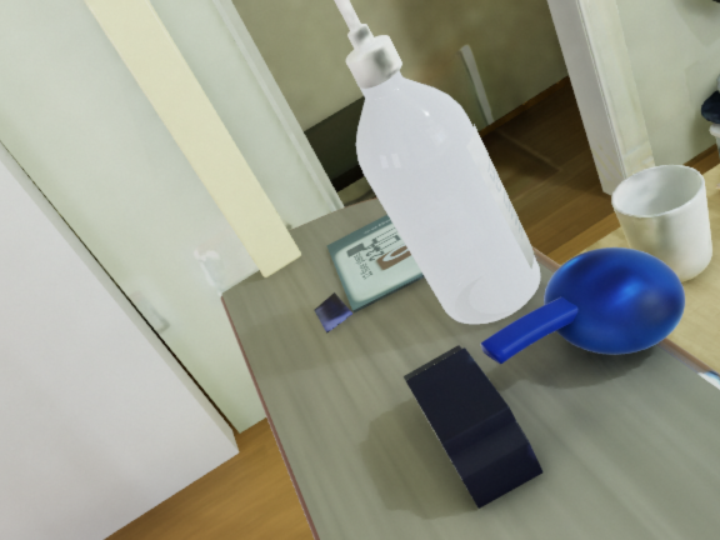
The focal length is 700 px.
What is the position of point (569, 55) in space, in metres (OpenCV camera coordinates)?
(0.619, -0.636, 2.107)

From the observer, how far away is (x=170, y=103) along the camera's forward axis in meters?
0.641

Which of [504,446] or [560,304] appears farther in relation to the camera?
[560,304]

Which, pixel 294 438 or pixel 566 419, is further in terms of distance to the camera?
pixel 294 438

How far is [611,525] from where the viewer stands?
385 mm

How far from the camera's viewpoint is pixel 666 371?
1.467 feet

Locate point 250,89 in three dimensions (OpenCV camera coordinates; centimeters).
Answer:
(-28.1, -46.4, 178.2)

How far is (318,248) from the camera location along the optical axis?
75.5 centimetres

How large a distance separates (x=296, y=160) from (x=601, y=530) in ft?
5.291

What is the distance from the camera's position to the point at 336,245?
73.4 centimetres

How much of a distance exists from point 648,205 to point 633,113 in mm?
1550

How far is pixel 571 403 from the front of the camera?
0.459m

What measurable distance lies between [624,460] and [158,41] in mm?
502

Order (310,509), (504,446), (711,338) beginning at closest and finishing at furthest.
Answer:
(504,446), (310,509), (711,338)

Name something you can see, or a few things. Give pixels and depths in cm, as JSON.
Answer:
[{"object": "blue scoop", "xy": [609, 279], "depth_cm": 45.1}, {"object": "dark curved block", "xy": [473, 419], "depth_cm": 41.5}, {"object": "white pump bottle", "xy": [428, 156], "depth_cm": 45.8}, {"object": "white mug", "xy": [675, 218], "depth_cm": 65.9}]

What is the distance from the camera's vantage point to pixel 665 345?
46.6 cm

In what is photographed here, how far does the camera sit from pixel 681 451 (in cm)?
40.2

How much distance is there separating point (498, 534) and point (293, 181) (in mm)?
1594
